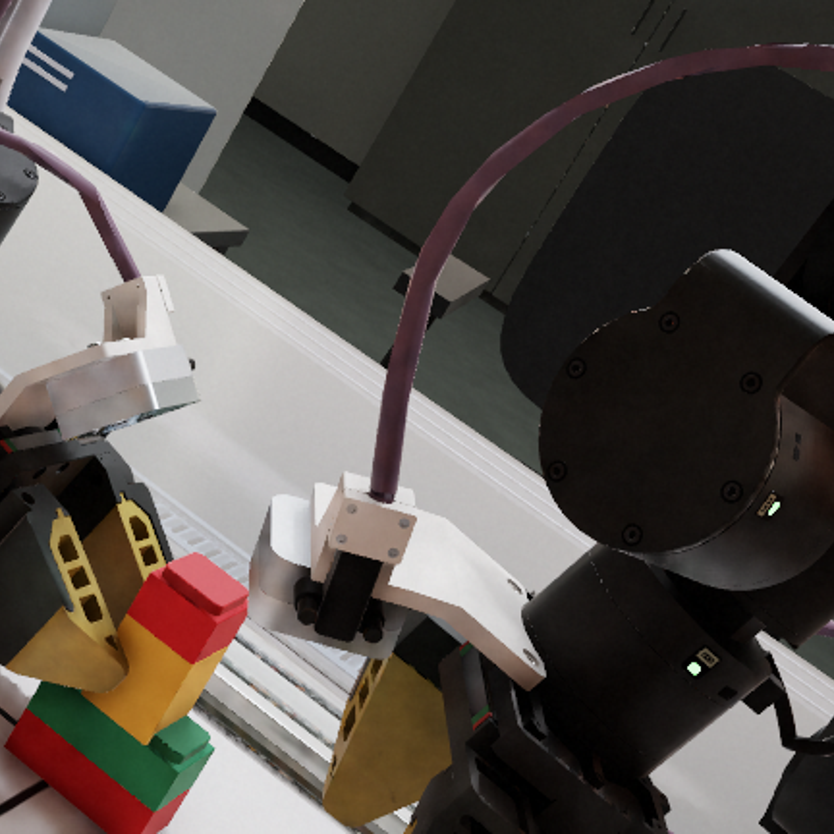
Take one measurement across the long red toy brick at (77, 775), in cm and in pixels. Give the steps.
Physical size ≈ 6.9 cm
Edge pixels: (6, 741), (169, 821)
Apparent size = √((169 - 6)² + (821 - 741)²) = 182 px
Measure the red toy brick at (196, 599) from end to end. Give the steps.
Physical size ≈ 3.6 cm
Edge pixels: (163, 642), (220, 569)
Apparent size = √((220 - 163)² + (642 - 569)²) = 93 px
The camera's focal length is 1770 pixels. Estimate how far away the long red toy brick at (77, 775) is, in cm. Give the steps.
Depth = focal length × physical size / apparent size = 1770 × 6.9 / 182 = 67.1 cm
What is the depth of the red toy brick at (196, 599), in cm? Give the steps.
Depth = focal length × physical size / apparent size = 1770 × 3.6 / 93 = 68.5 cm
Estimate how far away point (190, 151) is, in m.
1.616
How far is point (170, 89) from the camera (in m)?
1.587
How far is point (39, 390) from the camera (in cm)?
65.4
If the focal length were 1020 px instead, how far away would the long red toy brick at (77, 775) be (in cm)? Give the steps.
Depth = focal length × physical size / apparent size = 1020 × 6.9 / 182 = 38.7 cm
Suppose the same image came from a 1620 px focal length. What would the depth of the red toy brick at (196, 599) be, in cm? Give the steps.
Depth = focal length × physical size / apparent size = 1620 × 3.6 / 93 = 62.7 cm
